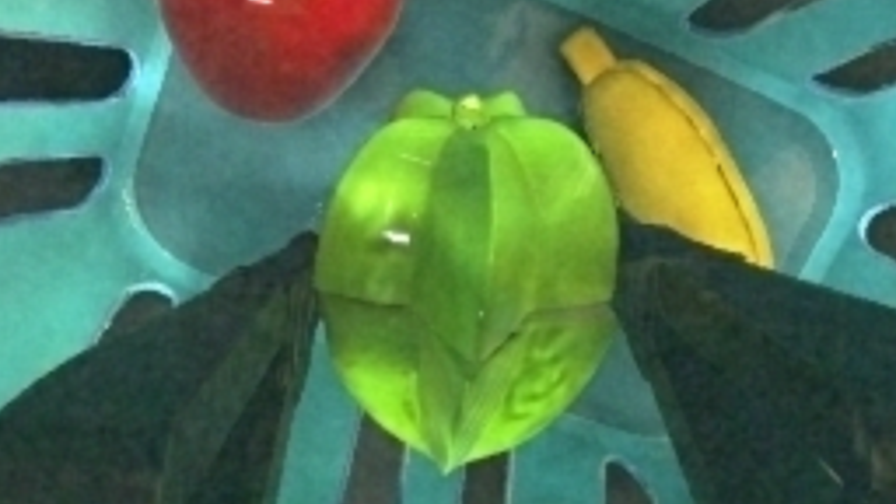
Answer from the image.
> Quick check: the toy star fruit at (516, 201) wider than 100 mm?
no
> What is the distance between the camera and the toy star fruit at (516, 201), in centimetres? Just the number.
12.0
